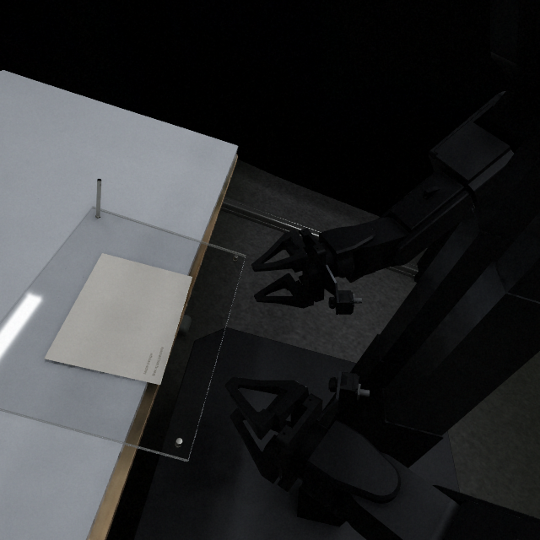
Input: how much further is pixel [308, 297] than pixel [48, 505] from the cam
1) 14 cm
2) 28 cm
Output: 2
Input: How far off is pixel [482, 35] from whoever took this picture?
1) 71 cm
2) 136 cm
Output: 2
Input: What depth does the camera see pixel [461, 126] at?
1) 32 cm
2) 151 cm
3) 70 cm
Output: 3
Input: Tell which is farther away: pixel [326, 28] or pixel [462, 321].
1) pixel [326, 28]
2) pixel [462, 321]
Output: 1
